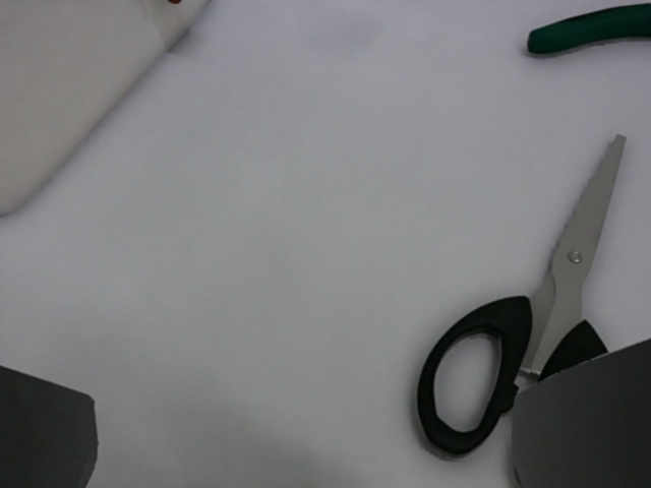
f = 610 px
Q: How far off is the green handled cutting pliers seen at (577, 27) from whoever took this picture?
A: 296 millimetres
Q: Need the farther of point (624, 87) and the black handled scissors seen at (537, 333) from the camera.
A: Point (624, 87)
Q: Depth reading at point (246, 281)?
A: 240 millimetres
Q: Point (426, 260) — depth?
A: 241 millimetres
